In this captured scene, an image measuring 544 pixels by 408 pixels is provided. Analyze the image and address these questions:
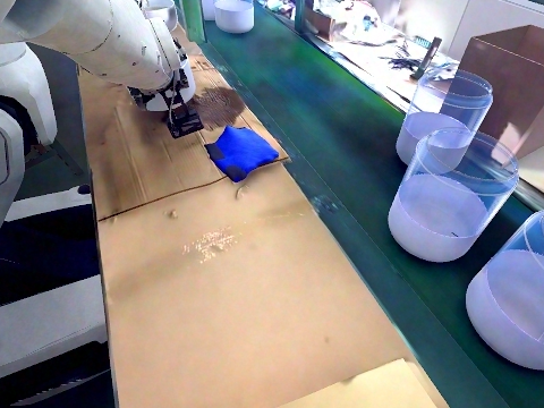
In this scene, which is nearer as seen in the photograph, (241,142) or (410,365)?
(410,365)

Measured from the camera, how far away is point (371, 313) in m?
0.46

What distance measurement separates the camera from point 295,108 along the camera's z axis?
0.88 m

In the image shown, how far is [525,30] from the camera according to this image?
2.406 feet

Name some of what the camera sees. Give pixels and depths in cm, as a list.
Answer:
- blue cloth (234, 155): 68.7 cm

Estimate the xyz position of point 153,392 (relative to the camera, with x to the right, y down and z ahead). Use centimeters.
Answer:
(-14.6, 23.6, 41.2)

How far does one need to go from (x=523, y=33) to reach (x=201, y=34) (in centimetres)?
99.5

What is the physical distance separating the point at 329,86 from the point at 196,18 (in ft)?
1.74

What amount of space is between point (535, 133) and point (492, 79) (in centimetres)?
16.1

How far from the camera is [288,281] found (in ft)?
1.64

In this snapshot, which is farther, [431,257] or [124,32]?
[431,257]

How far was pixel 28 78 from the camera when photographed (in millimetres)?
660

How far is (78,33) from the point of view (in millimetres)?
300

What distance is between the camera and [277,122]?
0.83 m

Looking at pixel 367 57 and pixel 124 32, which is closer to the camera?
pixel 124 32

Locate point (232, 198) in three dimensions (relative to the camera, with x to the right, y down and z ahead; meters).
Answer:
(-0.074, -0.010, 0.627)

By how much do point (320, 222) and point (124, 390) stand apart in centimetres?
37.6

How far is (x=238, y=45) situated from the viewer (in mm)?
1189
